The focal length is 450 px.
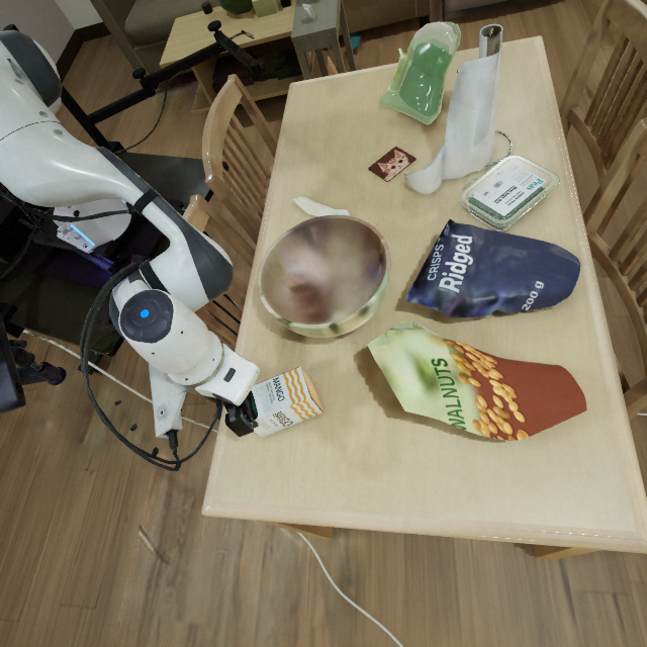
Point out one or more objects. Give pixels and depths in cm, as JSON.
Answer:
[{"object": "clear plastic container", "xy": [526, 189], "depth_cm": 97.0}, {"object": "dark blue bag", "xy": [460, 261], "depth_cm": 87.3}, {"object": "paper towel roll", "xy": [468, 132], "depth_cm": 97.5}, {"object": "bowl", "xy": [310, 298], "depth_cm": 102.5}]

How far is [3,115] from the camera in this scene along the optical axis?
21.81 inches

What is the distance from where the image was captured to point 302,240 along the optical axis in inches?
39.74

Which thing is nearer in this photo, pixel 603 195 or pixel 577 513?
pixel 577 513

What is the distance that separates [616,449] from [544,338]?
22.2cm

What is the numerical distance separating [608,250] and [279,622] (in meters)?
1.426

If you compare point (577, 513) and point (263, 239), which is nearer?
point (577, 513)

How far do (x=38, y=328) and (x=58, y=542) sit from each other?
3.368 feet

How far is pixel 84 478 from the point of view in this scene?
71.68 inches

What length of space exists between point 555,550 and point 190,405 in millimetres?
1371

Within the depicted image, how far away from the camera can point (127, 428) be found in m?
1.884

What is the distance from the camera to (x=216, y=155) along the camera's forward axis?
1.261 meters

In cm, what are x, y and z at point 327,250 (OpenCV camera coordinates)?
(0.8, -16.7, 102.9)

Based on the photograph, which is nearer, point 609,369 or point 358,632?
point 609,369

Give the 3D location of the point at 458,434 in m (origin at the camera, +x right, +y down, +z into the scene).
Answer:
(0.242, 0.199, 0.812)

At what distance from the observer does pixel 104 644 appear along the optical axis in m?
1.501

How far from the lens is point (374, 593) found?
1377 millimetres

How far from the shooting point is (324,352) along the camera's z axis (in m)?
0.962
